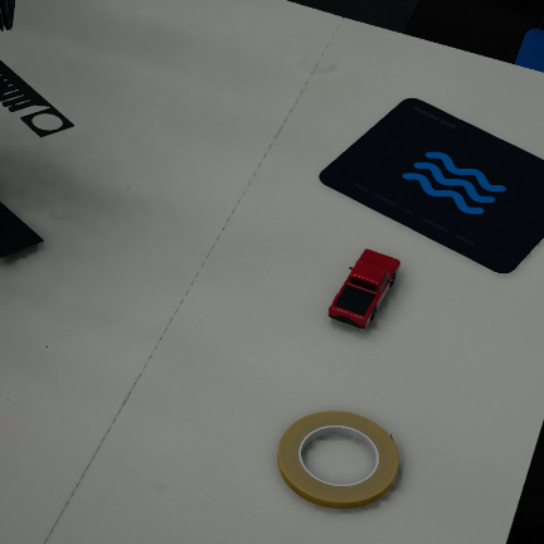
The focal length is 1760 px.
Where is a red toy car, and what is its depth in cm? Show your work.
Location: (354, 302)
Edge pixels: (346, 279), (382, 297)
Apparent span = sqrt((382 - 346)^2 + (297 - 279)^2) = 40 px
Physical span ≈ 4.3 cm
Distance = focal length * physical span / apparent span = 1760 * 4.3 / 40 = 189.2 cm
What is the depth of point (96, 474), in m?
1.646
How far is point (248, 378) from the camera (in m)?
1.767
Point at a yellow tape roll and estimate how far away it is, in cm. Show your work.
Location: (311, 431)
Edge pixels: (277, 459), (399, 459)
Apparent span = 399 - 277 = 122 px
Physical span ≈ 11.8 cm
Distance = focal length * physical span / apparent span = 1760 * 11.8 / 122 = 170.2 cm
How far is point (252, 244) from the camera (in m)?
1.915
